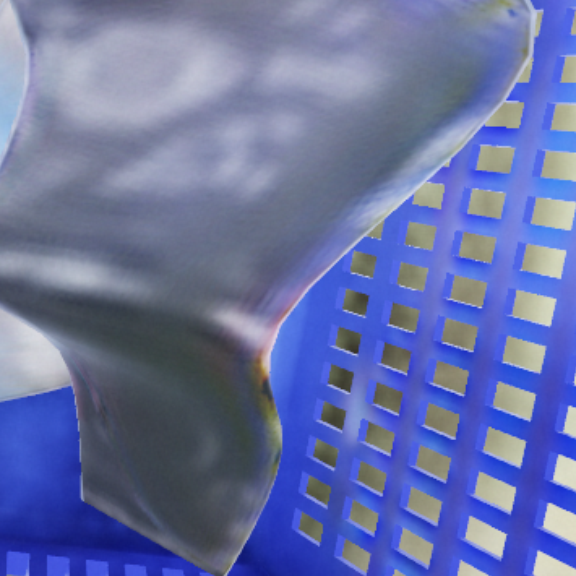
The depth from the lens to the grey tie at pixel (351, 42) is 176 millimetres.
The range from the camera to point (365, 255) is 257 millimetres.
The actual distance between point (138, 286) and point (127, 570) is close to 87 millimetres.
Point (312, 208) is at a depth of 174 millimetres.
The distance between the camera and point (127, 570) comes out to 236 millimetres.
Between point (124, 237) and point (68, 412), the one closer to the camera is point (124, 237).
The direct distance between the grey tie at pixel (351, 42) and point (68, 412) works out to 104 millimetres.
